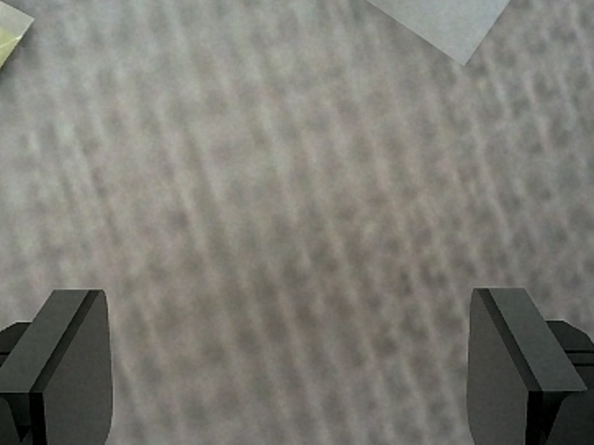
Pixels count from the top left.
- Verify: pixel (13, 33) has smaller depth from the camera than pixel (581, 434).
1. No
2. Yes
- 1
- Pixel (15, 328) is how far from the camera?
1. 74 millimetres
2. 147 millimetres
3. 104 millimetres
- 2
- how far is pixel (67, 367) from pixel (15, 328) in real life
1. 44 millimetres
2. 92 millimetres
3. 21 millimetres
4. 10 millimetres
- 3
